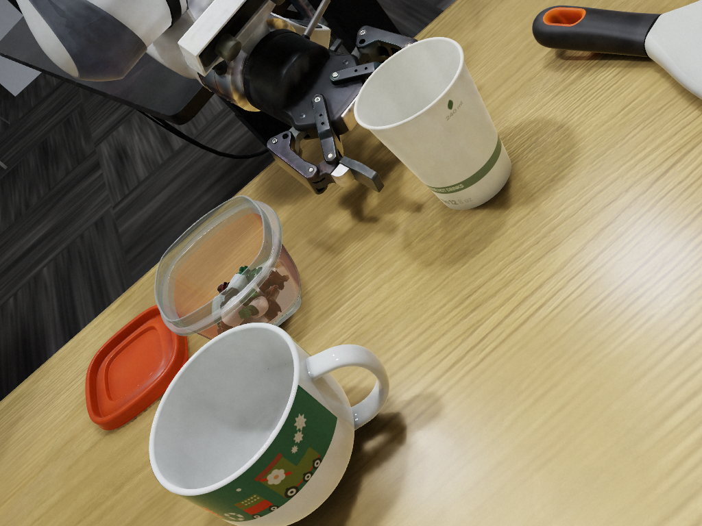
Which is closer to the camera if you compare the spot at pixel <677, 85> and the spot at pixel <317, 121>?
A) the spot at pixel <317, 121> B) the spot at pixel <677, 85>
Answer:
B
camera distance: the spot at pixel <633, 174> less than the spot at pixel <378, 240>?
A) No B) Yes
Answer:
B
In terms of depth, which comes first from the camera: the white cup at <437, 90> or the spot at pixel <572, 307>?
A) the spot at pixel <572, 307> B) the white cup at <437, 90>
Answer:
A
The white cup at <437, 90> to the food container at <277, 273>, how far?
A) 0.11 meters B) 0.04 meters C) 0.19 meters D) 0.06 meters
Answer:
C
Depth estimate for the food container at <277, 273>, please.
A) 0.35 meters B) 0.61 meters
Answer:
B
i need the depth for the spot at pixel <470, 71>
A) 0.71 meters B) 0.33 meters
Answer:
A
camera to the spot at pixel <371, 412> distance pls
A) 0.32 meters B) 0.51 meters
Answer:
B
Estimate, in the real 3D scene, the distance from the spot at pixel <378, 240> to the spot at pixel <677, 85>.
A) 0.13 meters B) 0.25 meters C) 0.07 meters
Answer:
B
